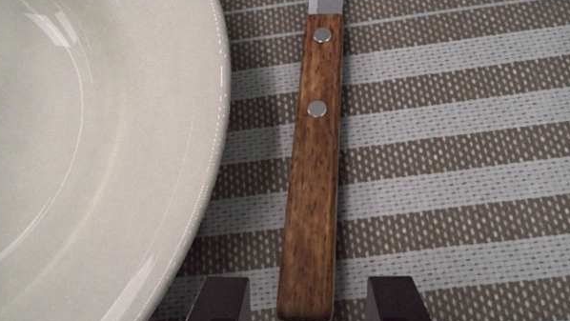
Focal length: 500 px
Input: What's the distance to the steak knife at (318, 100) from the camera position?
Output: 15.5 centimeters
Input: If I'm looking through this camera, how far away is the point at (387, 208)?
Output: 15.0 centimeters
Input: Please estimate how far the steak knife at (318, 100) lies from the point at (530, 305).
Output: 8.3 centimeters
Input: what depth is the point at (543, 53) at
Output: 16.0 centimeters
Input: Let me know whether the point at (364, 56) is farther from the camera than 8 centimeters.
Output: yep
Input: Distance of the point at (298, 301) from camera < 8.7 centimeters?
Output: nope
